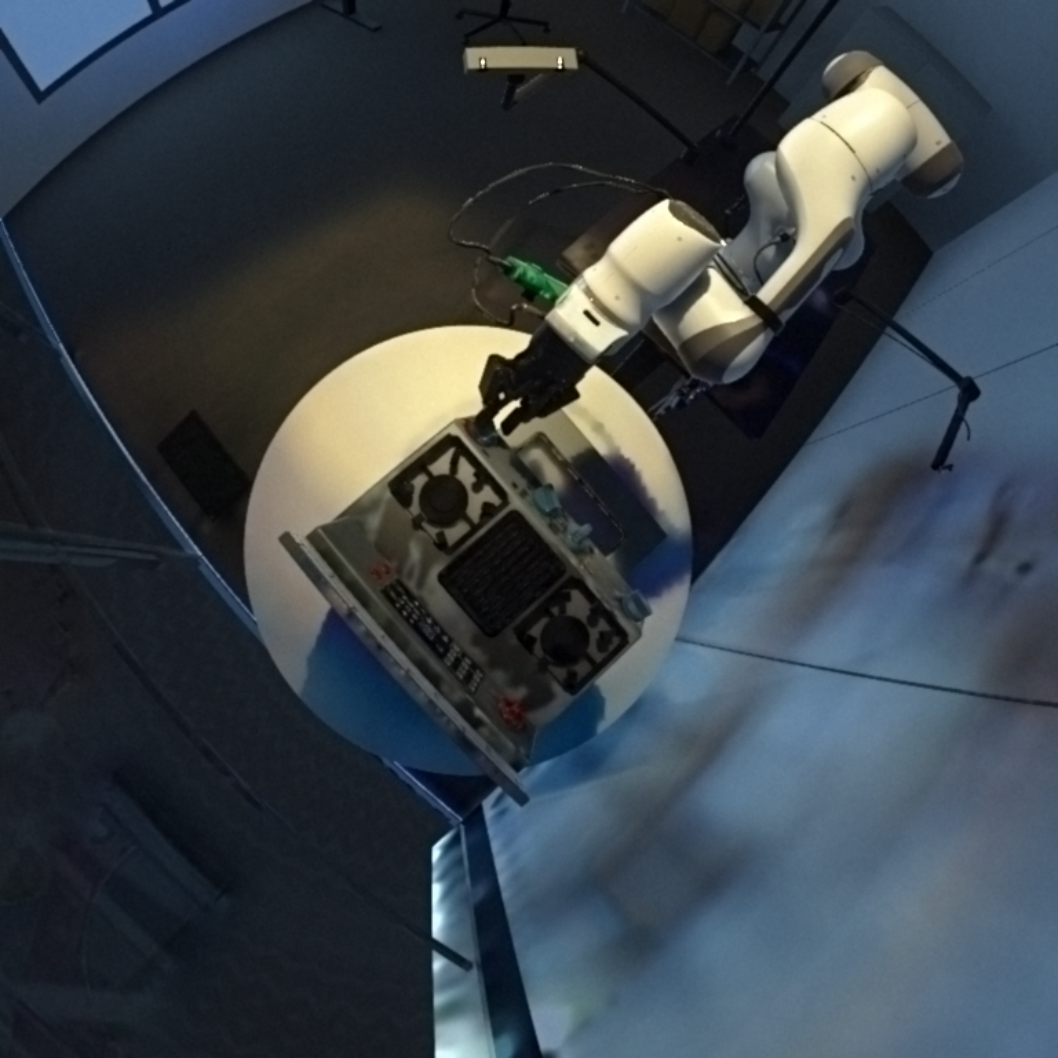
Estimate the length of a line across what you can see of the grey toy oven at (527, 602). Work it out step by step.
Actual size ≈ 36.5 cm
Opposite edges: (404, 458), (595, 681)
Size in the image = √((595 - 404)² + (681 - 458)²) = 294 px
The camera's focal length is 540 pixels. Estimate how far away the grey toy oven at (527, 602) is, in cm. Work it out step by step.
Distance from the camera = focal length · actual size / size in the image = 540 · 36.5 / 294 = 67.0 cm
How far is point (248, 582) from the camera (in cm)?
93.4
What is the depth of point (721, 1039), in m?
0.498
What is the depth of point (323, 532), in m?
0.550
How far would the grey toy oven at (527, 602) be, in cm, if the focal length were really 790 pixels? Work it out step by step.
Distance from the camera = focal length · actual size / size in the image = 790 · 36.5 / 294 = 98.1 cm
